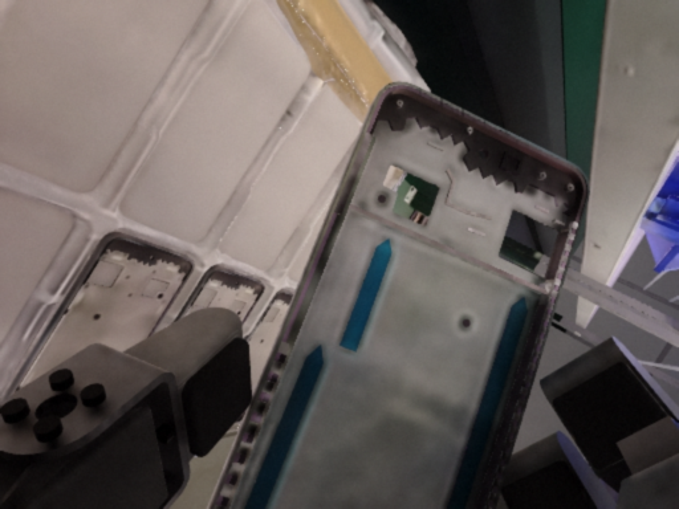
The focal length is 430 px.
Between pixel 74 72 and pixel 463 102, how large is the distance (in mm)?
970

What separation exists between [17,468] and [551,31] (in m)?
1.496

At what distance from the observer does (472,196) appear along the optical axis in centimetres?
13.8

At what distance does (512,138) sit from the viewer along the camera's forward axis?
0.137m

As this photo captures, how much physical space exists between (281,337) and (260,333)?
0.350 meters

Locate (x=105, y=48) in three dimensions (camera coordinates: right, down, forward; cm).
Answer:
(-12.5, -11.0, 23.1)

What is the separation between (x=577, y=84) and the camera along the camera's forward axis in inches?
65.78

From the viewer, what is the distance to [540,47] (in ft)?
4.053

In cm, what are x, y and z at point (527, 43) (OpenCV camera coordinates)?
(49.9, -56.2, 115.6)

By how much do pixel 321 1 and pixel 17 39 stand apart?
202 millimetres

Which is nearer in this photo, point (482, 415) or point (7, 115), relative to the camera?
point (482, 415)

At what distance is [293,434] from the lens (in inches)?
4.74

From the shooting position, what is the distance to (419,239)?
0.130m

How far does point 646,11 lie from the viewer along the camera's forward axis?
187 mm

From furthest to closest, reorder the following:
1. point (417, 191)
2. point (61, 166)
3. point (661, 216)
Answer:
point (417, 191), point (661, 216), point (61, 166)

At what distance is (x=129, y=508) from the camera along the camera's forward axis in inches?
3.28

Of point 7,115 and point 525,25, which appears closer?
point 7,115
